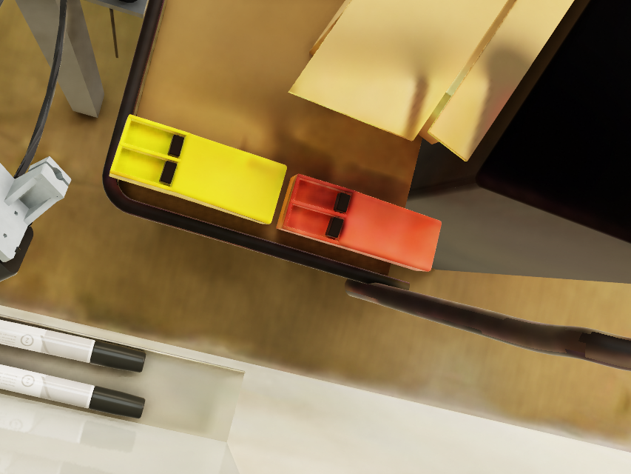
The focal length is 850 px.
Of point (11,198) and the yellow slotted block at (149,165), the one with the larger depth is the yellow slotted block at (149,165).
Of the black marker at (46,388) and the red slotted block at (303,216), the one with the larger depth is the red slotted block.
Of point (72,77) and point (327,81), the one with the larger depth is point (72,77).
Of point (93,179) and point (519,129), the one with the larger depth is point (93,179).
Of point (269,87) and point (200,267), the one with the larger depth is point (200,267).
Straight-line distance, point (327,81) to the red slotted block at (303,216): 145 mm.
